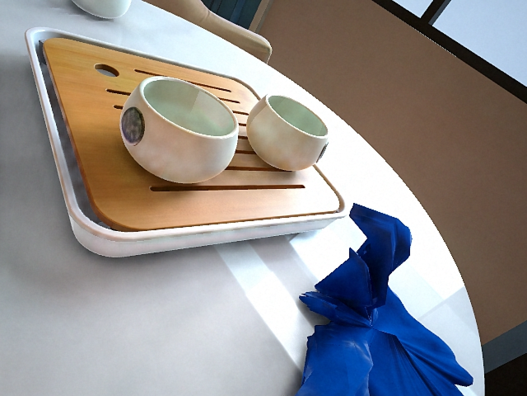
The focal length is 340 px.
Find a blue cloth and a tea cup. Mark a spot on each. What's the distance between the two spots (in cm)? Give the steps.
Blue cloth: pixel (361, 347), depth ~ 17.8 cm
Tea cup: pixel (168, 147), depth ~ 16.8 cm
Gap across the image ~ 14.2 cm
Depth gap = 17.8 - 16.8 = 1.0 cm
Straight-line distance = sqrt(gap across the image**2 + depth gap**2) = sqrt(14.2**2 + 1.0**2) = 14.2 cm
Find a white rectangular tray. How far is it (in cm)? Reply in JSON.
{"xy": [161, 242], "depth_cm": 17.5}
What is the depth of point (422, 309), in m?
0.268
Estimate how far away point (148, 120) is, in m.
0.166
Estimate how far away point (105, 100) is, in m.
0.225
